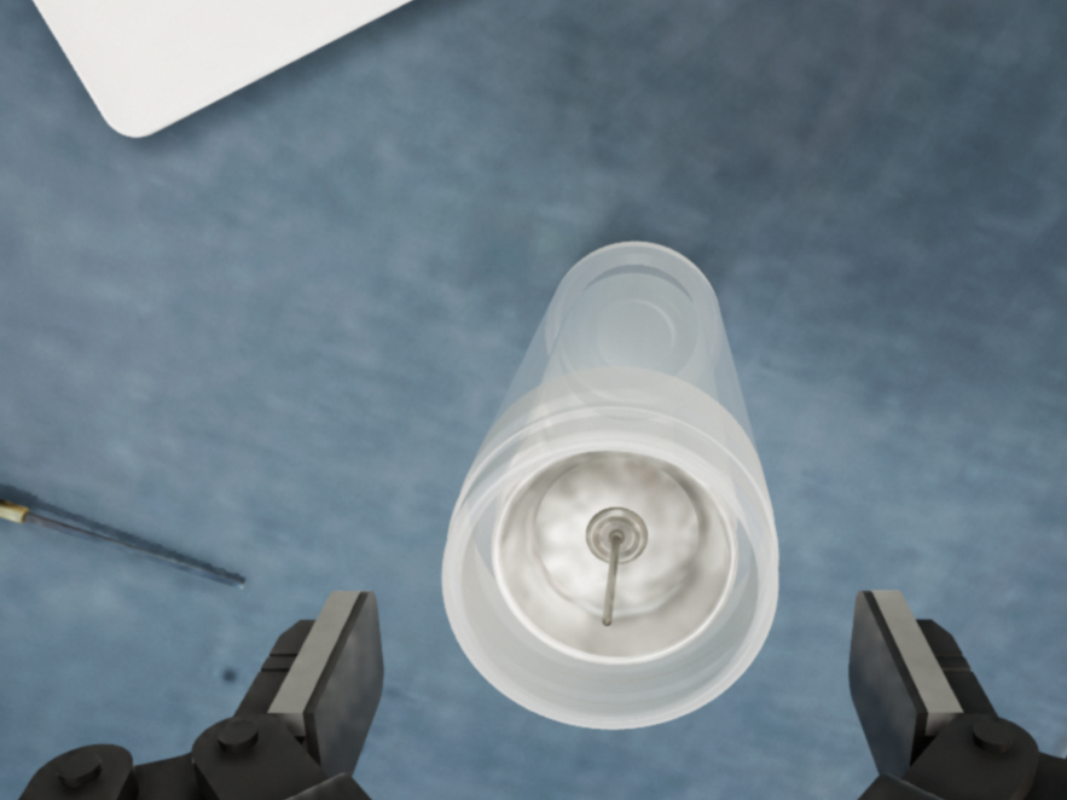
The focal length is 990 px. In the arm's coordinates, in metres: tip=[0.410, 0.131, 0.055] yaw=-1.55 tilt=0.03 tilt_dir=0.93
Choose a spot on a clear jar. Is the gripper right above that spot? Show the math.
Clear jar: at (577, 378)
Where the gripper would land: (618, 571)
Offset right in the image ≈ -0.008 m
Offset up in the image ≈ 0.038 m
Image right, in the arm's axes = (cos(yaw), sin(yaw)) = (cos(-1.55), sin(-1.55)) = (0.021, -1.000)
Image up, in the arm's axes = (-sin(yaw), cos(yaw)) = (1.000, 0.021)
Move = offset right × image right + offset up × image up = -0.008 × (0.021, -1.000) + 0.038 × (1.000, 0.021) = (0.038, 0.009) m
New position = tip + move = (0.410, 0.131) + (0.038, 0.009) = (0.448, 0.140) m
Length of the move = √(0.038² + 0.009²) = 0.039 m
Lined up (within 0.02 m)? 0.039 ≥ 0.02, so no
